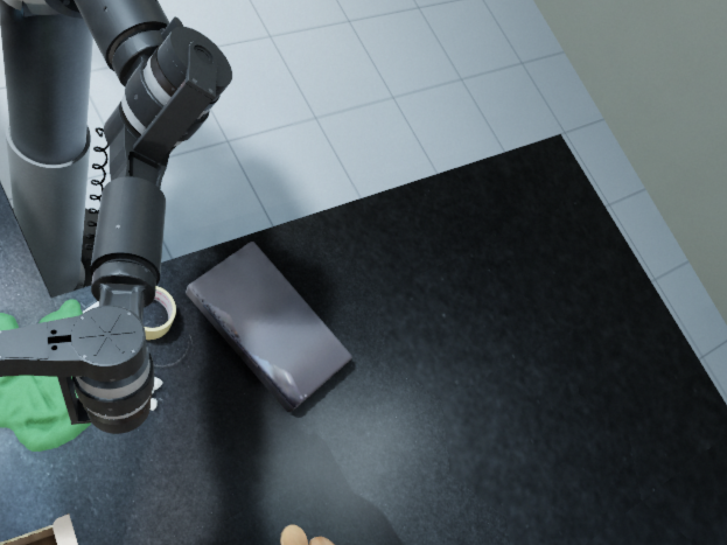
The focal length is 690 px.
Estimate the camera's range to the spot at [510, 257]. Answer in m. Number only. 1.73
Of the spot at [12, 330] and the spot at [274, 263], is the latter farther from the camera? Yep.
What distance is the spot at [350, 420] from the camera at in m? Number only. 1.38
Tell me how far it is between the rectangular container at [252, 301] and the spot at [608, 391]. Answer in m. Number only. 0.90
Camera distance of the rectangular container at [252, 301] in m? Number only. 1.36
